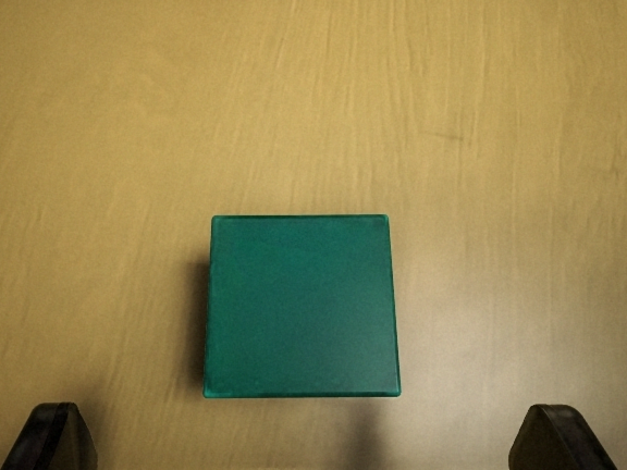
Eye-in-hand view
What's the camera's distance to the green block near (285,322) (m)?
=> Approx. 0.117m.
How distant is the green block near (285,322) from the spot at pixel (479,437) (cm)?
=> Approx. 9.1cm.
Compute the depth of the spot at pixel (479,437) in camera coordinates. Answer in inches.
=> Approx. 6.3in.
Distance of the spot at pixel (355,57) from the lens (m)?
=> Approx. 0.205m.
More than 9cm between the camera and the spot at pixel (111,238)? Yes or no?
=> Yes.
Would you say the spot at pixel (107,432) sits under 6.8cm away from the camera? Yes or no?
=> No.
